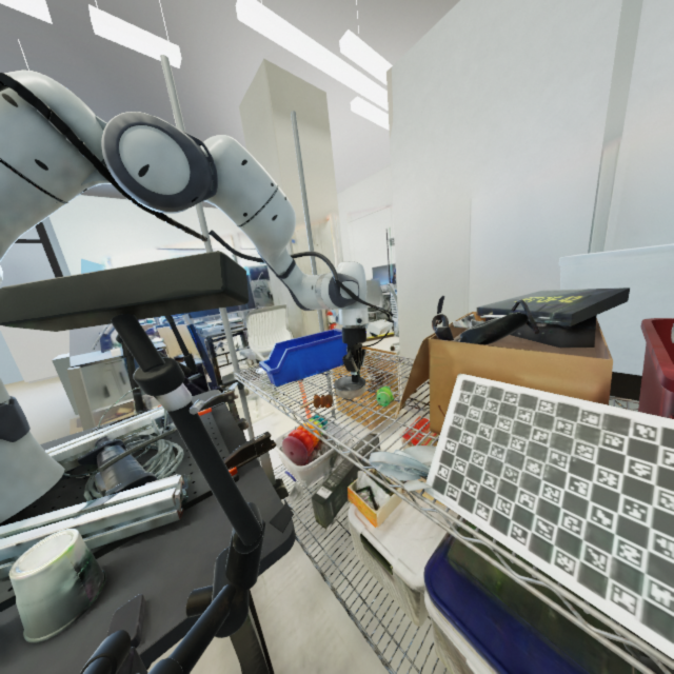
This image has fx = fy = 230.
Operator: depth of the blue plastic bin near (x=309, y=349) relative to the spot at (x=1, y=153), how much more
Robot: The blue plastic bin near (x=309, y=349) sits 59.9 centimeters further back.
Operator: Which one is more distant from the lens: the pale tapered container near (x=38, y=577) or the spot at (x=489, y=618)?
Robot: The spot at (x=489, y=618).
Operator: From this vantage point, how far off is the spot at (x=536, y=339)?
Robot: Somewhere near 47.4 centimeters.
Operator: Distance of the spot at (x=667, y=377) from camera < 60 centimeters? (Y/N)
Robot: Y
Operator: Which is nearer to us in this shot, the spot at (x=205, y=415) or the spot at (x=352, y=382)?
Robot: The spot at (x=205, y=415), by the look of it.
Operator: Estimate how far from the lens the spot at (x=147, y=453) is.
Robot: Somewhere near 46.2 centimeters.
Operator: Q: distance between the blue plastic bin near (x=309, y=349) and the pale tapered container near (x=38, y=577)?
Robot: Estimated: 68.0 centimeters.
